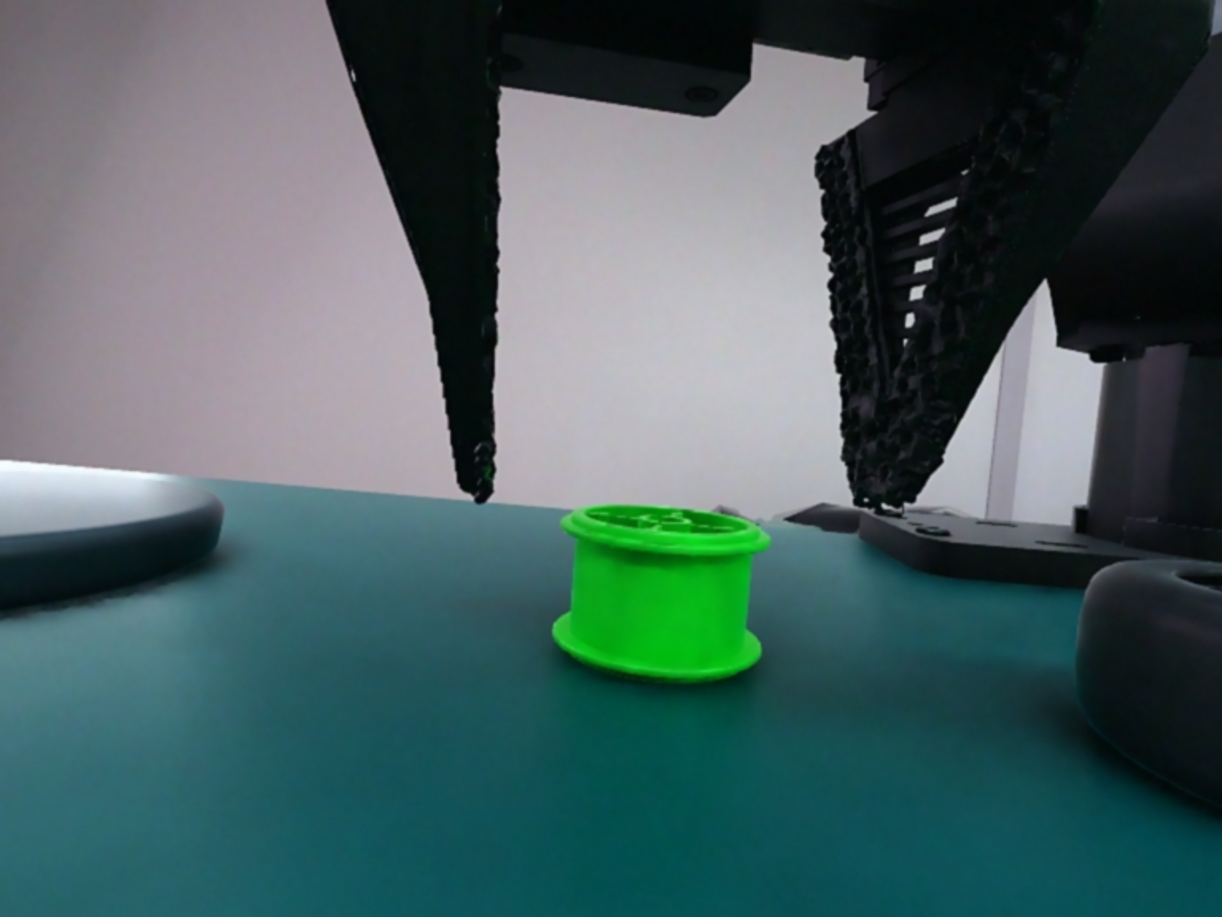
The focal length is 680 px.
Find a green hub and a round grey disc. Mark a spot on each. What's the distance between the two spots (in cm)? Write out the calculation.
Green hub: pixel (664, 628), depth ≈ 9.9 cm
Round grey disc: pixel (73, 551), depth ≈ 11.3 cm
Gap in the image plane ≈ 9.7 cm
Depth gap = 11.3 − 9.9 = 1.4 cm
Straight-line distance = √(gap in the image plane² + depth gap²) = √(9.7² + 1.4²) = 9.8 cm
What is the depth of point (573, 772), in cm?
7.3
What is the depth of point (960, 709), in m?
0.099
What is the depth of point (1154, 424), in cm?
20.7
